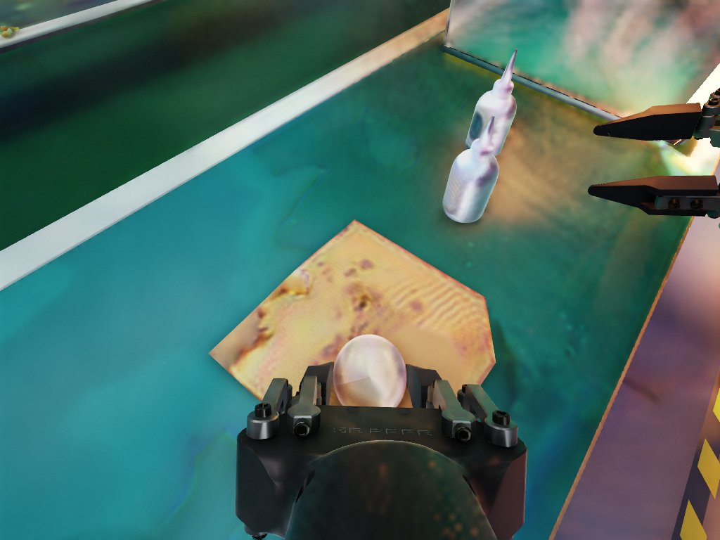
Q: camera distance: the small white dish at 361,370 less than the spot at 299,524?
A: nope
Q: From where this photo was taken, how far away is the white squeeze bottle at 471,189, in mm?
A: Roughly 288 mm from the viewpoint.
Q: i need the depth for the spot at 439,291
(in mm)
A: The camera is 278 mm from the spot at 439,291.
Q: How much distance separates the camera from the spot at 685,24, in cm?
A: I'd say 33 cm.
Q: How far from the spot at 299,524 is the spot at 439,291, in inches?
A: Just about 9 in.
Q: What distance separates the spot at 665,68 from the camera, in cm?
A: 36 cm from the camera.
